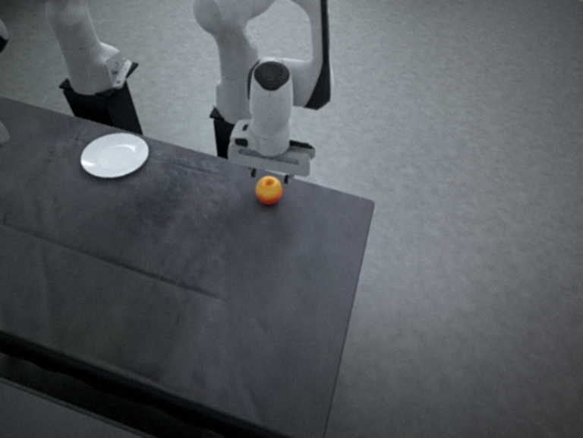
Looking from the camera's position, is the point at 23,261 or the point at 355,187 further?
the point at 355,187

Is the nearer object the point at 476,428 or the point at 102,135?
the point at 102,135

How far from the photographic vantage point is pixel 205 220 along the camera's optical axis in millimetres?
913

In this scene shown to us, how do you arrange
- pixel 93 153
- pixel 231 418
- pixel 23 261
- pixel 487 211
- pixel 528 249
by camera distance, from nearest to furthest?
pixel 231 418, pixel 23 261, pixel 93 153, pixel 528 249, pixel 487 211

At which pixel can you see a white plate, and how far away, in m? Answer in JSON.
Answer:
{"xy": [112, 155], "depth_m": 1.016}

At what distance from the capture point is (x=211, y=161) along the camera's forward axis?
3.409 feet

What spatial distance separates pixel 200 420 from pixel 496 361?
131.3cm

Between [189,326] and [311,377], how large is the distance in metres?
0.269

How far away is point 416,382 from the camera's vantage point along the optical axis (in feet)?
4.793

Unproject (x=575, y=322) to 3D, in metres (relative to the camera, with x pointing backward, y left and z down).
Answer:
(-1.674, -1.314, 0.479)

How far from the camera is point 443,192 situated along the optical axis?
2106 millimetres

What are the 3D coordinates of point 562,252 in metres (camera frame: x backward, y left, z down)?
(-1.914, -1.430, 0.175)

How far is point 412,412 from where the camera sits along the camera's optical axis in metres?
1.392

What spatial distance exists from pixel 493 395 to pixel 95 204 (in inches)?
62.79

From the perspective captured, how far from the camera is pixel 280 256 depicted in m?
0.868

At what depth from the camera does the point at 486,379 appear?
149.0 centimetres

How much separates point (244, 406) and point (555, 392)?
1.464 m

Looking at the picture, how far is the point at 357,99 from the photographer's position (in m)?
2.588
